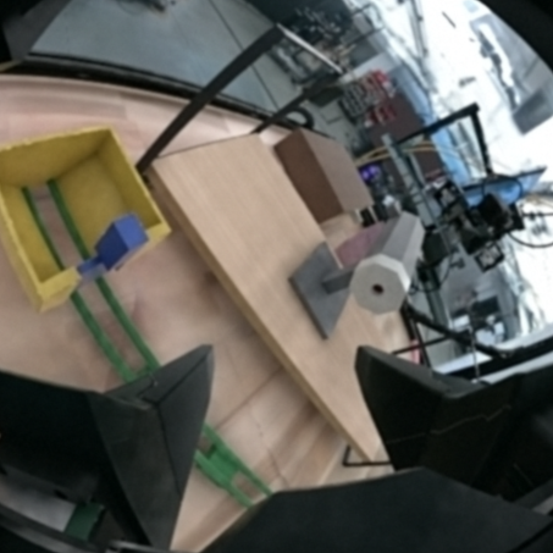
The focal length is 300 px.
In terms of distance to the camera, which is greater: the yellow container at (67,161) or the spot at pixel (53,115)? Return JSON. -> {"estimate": "spot at pixel (53,115)"}
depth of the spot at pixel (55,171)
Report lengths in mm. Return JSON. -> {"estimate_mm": 139}
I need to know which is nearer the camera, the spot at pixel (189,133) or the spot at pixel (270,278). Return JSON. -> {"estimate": "spot at pixel (270,278)"}
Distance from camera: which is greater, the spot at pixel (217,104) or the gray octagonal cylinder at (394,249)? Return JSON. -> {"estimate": "spot at pixel (217,104)"}
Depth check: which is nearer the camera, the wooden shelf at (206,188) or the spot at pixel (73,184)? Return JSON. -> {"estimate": "spot at pixel (73,184)"}
